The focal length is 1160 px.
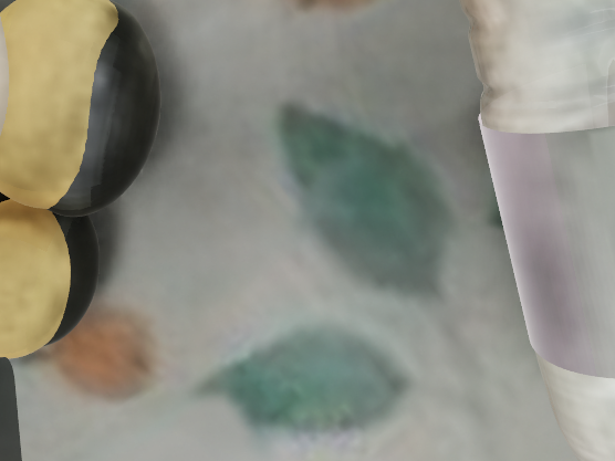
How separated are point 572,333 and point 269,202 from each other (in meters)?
0.073

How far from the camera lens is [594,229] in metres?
0.182

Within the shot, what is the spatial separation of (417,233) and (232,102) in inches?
1.81

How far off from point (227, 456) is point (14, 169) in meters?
0.084

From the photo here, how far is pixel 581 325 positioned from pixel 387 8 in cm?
7.6

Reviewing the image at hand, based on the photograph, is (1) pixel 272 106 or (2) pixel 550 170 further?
(1) pixel 272 106

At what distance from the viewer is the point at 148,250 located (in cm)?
24.3

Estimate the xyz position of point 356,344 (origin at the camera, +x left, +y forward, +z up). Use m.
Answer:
(-0.010, 0.246, -0.024)

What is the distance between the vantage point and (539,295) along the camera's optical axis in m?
0.198

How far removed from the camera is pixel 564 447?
0.819ft

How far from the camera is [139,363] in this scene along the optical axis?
250 mm

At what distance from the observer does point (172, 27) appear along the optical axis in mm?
231

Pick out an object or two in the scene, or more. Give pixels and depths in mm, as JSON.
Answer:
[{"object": "plush doll", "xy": [53, 123], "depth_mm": 201}]

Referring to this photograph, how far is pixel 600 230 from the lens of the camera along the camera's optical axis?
181mm

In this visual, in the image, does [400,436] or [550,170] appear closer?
[550,170]

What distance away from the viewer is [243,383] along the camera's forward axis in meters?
0.250

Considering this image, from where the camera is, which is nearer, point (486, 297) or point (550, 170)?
point (550, 170)

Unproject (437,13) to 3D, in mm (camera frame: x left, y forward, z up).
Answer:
(-25, 227, 42)
